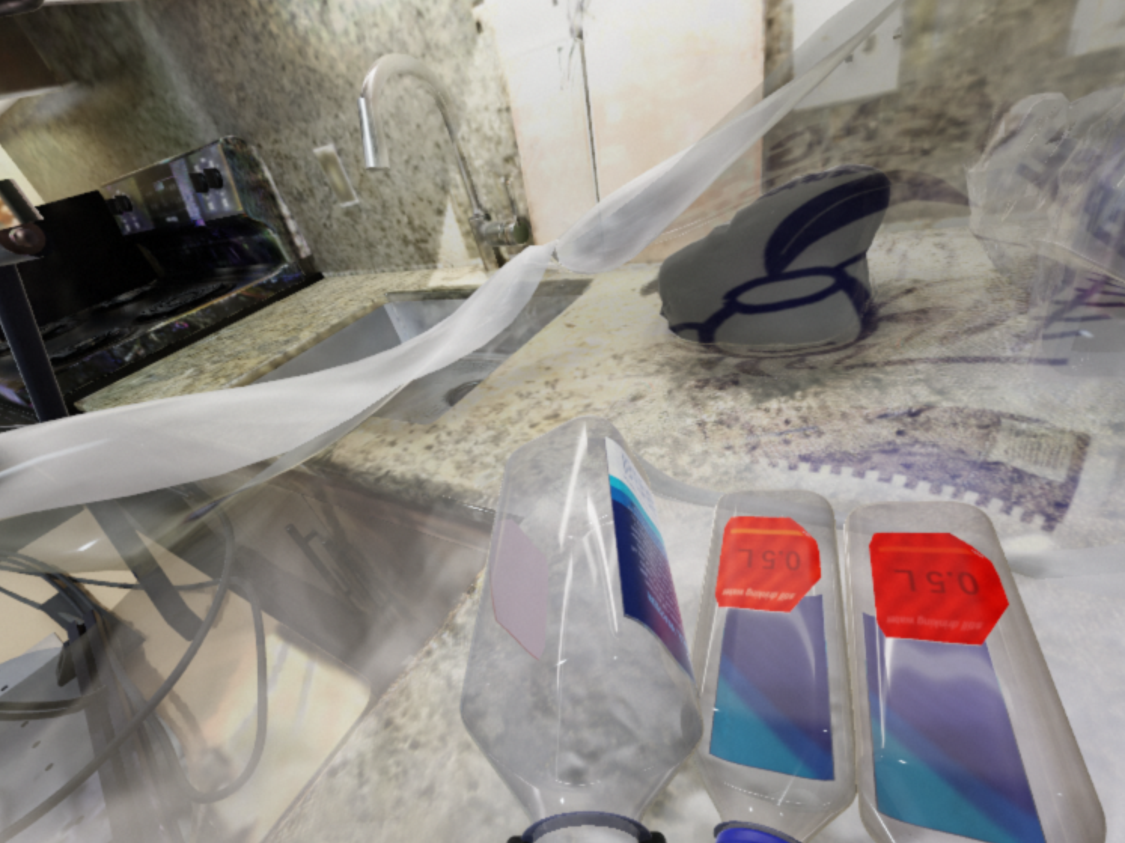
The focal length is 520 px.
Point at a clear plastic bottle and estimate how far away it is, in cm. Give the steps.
Position in the image: (785, 572)
Endpoints: (773, 489), (773, 835)
Size in the image = 835 - 489 = 346 px
Real size ≈ 14.9 cm
Distance = focal length * real size / size in the image = 520 * 14.9 / 346 = 22.4 cm
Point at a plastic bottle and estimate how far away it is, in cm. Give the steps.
Position in the image: (982, 812)
Endpoints: (855, 779), (1061, 700)
Size in the image = sqrt((1061 - 855)^2 + (779 - 700)^2) = 221 px
Real size ≈ 6.8 cm
Distance = focal length * real size / size in the image = 520 * 6.8 / 221 = 16.0 cm
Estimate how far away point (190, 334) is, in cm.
114.3
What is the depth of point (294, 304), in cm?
120.5
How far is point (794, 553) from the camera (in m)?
0.237
